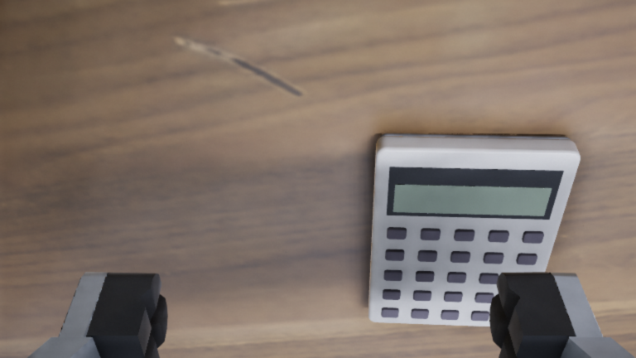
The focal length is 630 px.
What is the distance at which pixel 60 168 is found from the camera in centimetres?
20.6

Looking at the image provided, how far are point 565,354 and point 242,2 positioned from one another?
11.3cm

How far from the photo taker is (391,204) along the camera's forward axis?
19.4 cm

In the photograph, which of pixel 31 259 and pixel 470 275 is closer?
pixel 470 275

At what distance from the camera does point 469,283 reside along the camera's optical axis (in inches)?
8.49

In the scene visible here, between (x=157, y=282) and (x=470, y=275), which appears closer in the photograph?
(x=157, y=282)

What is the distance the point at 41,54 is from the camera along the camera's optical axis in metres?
0.179

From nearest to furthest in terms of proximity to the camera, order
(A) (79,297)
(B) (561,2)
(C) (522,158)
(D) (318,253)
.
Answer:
(A) (79,297), (B) (561,2), (C) (522,158), (D) (318,253)

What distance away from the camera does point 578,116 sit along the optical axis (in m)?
0.181

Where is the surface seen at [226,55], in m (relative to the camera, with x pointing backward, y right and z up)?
(-0.175, -0.025, 0.034)

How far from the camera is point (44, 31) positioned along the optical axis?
17.4 centimetres

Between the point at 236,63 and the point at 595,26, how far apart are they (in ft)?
0.314

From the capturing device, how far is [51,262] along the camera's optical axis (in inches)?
9.31

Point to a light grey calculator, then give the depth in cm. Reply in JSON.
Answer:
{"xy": [488, 183], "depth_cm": 18.6}

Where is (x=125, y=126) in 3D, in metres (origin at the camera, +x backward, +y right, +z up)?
(-0.193, -0.059, 0.016)

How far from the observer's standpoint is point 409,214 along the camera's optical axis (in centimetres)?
19.6

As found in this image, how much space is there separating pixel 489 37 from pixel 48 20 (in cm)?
11.9
